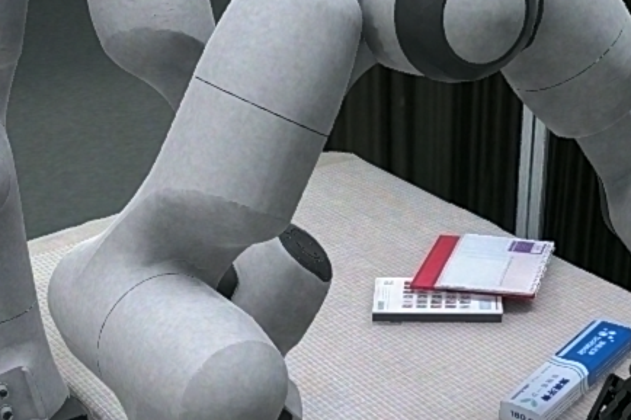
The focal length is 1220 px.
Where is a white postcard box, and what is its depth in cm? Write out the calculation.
Location: (410, 307)
Edge pixels: (374, 300), (501, 300)
Size in pixels = 501 - 374 = 127 px
Real size ≈ 17.0 cm
Depth = focal length × real size / size in pixels = 1220 × 17.0 / 127 = 163.3 cm
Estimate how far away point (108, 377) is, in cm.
91.4
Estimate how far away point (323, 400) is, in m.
1.472
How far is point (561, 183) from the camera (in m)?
2.298
